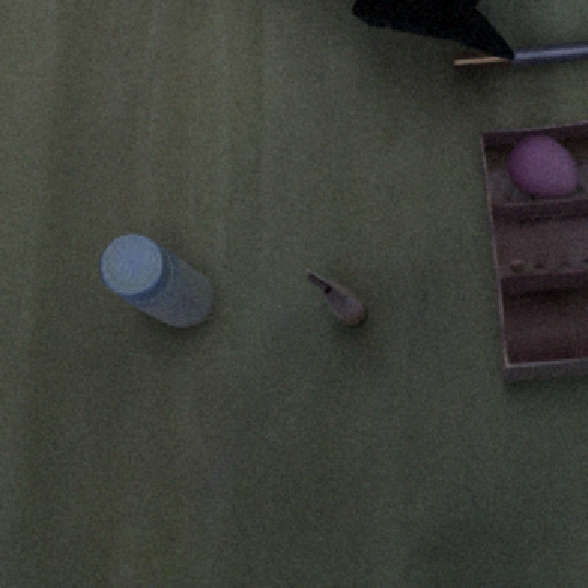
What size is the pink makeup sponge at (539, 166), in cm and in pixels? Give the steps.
Actual size ≈ 4.6 cm
Endpoints: (508, 166), (577, 166)
Size in pixels = 577 - 508 = 69 px
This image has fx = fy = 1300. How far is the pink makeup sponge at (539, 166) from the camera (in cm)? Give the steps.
Depth = focal length × actual size / size in pixels = 1300 × 4.6 / 69 = 86.7 cm
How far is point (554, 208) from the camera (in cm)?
86.2
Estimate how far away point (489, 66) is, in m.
0.902
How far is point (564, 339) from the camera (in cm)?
86.2
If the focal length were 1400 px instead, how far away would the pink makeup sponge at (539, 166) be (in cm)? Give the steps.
Depth = focal length × actual size / size in pixels = 1400 × 4.6 / 69 = 93.3 cm
